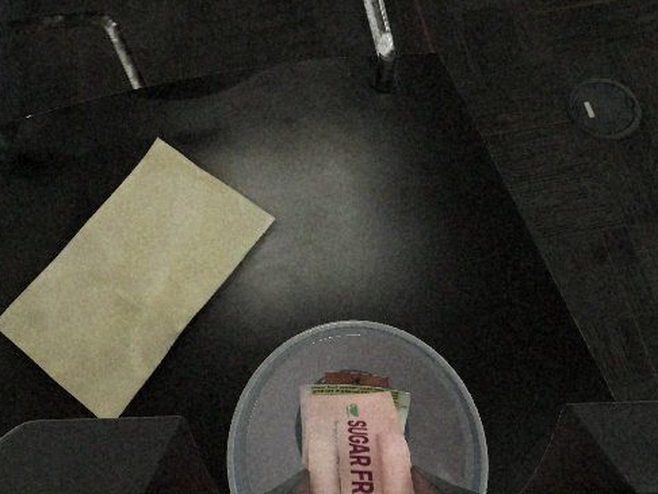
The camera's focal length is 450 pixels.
> For this image, is the beige napkin at <149, 267> less than 0.2 metres away from the camera? Yes or no?
No.
> Tell me which of the surface at <213, 27> and the surface at <599, 251> sits nearer to the lens.
The surface at <599, 251>.
> Tell me the distance from the viewpoint to the surface at <259, 64>.
About 1.55 metres.
> Which is nearest the camera out of the surface at <362, 482> and the surface at <531, 395>?
The surface at <362, 482>.
> Estimate the camera's range to the surface at <600, 22>.
About 1.57 metres.
> Need depth of the surface at <611, 96> from the camera.
About 1.47 metres.
